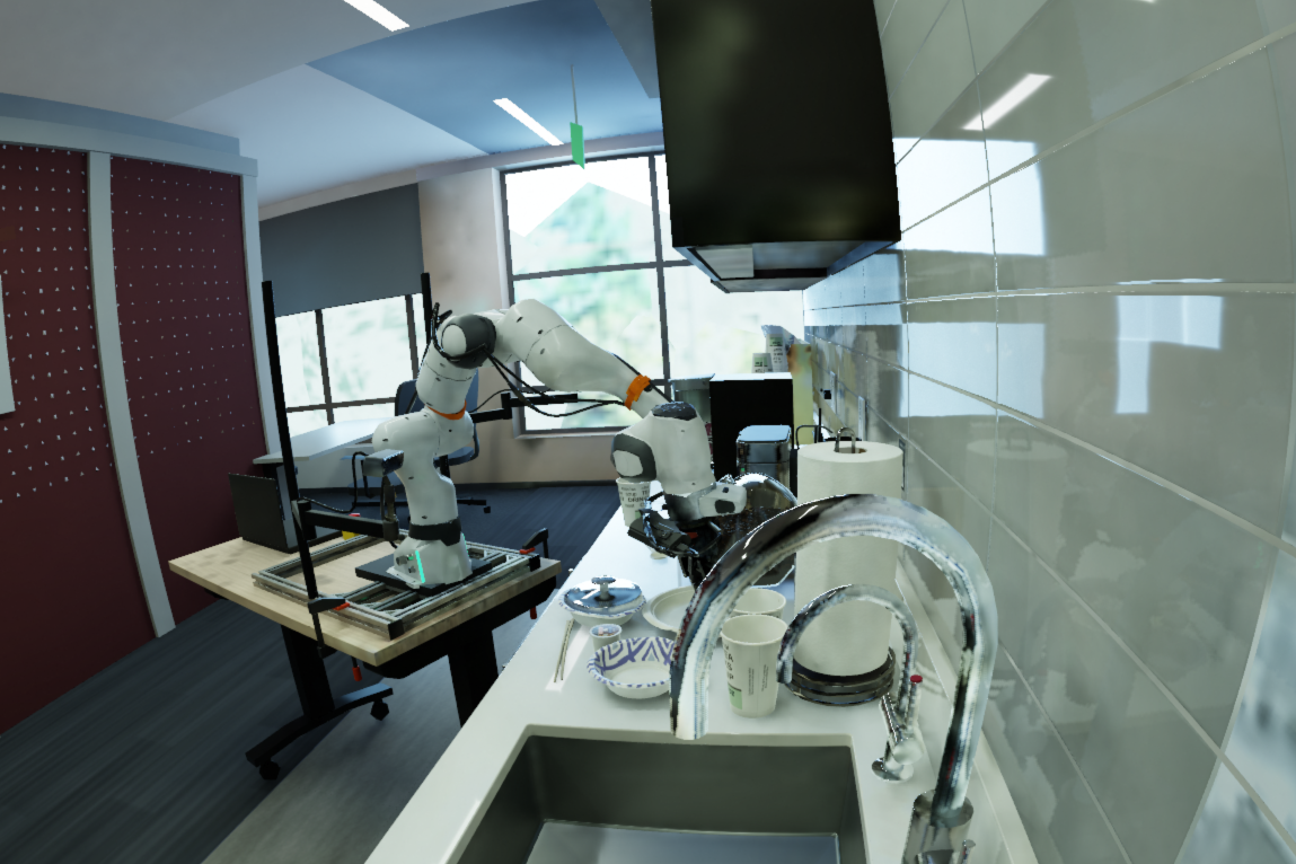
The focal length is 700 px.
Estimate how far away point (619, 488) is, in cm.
171.0
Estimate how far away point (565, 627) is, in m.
1.171
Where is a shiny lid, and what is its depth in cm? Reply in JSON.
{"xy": [591, 597], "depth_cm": 117.0}
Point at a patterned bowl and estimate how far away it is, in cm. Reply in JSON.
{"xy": [638, 669], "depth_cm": 101.7}
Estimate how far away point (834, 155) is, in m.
0.901
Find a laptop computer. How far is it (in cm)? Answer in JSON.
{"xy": [269, 523], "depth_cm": 204.0}
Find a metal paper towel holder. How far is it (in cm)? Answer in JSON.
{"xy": [818, 679], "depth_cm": 86.9}
